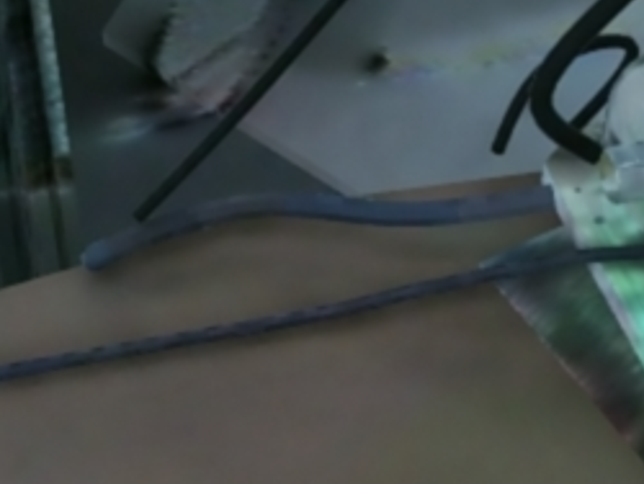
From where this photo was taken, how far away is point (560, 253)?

about 86cm

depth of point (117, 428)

about 79cm

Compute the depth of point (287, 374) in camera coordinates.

about 81cm

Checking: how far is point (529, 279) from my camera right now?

about 84cm

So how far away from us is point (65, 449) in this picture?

about 78cm

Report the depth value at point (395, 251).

about 87cm

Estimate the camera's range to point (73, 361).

about 81cm

